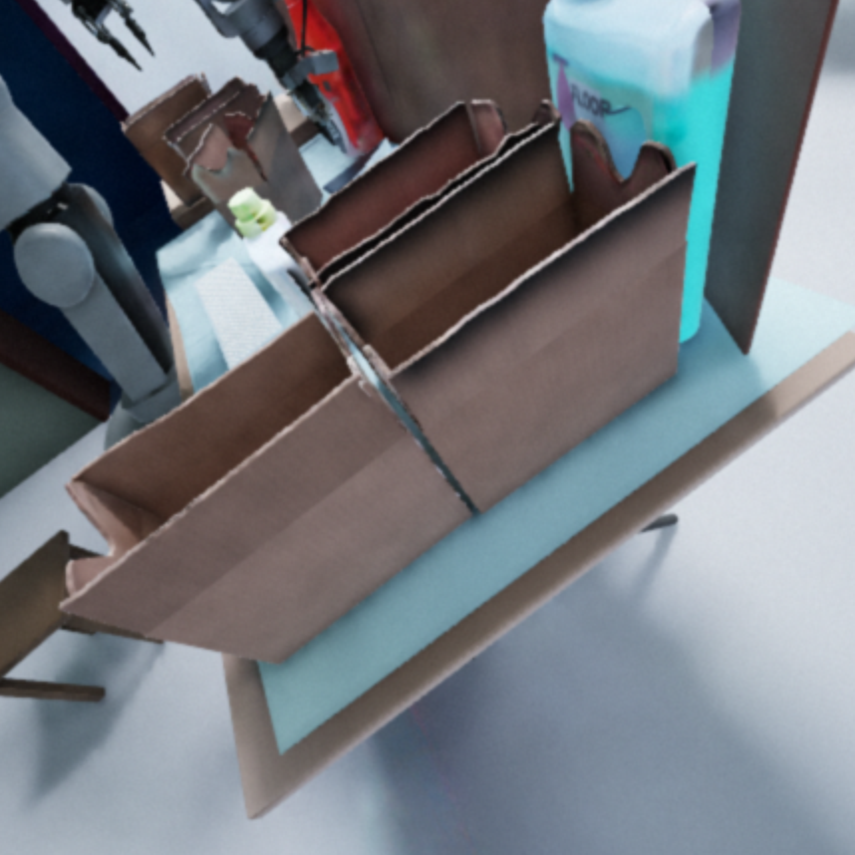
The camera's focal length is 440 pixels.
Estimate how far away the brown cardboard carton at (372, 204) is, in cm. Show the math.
Actual size ≈ 22.4 cm
Opposite edges: (291, 257), (505, 121)
Size in pixels = √((505 − 291)² + (257 − 121)²) = 254 px
Depth = focal length × actual size ÷ size in pixels = 440 × 22.4 ÷ 254 = 38.8 cm
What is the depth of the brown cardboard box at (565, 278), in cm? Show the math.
Actual size ≈ 20.8 cm
Opposite edges: (398, 401), (693, 186)
Size in pixels = √((693 − 398)² + (401 − 186)²) = 365 px
Depth = focal length × actual size ÷ size in pixels = 440 × 20.8 ÷ 365 = 25.1 cm
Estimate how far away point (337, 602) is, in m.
0.360
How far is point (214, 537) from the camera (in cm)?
25.4
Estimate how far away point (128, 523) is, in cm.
31.9
